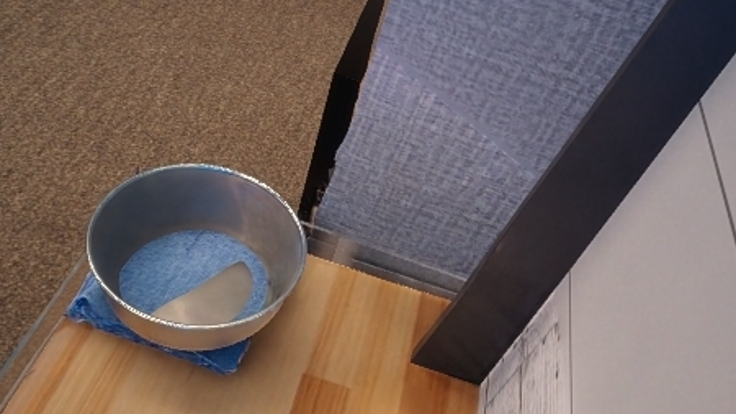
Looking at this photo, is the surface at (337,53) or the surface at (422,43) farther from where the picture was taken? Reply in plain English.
Seen from the camera, of the surface at (337,53) and the surface at (422,43) the further one is the surface at (337,53).

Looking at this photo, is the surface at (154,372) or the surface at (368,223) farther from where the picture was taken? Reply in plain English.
Seen from the camera, of the surface at (154,372) and the surface at (368,223) the further one is the surface at (368,223).

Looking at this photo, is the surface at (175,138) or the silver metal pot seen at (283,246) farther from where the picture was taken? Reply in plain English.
Seen from the camera, of the surface at (175,138) and the silver metal pot seen at (283,246) the further one is the surface at (175,138).

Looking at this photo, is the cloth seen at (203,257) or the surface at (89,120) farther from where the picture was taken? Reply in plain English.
Seen from the camera, of the cloth seen at (203,257) and the surface at (89,120) the further one is the surface at (89,120).

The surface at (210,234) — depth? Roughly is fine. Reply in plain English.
The distance between the lens and the surface at (210,234) is 42 cm.

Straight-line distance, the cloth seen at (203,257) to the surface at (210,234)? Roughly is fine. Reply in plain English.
The real-world distance between the cloth seen at (203,257) and the surface at (210,234) is approximately 2 cm.

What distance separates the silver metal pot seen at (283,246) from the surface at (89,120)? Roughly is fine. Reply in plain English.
The 3D distance between the silver metal pot seen at (283,246) and the surface at (89,120) comes to 94 cm.

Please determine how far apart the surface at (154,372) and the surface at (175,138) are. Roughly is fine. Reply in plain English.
A string stretched from the surface at (154,372) to the surface at (175,138) would measure 93 cm.

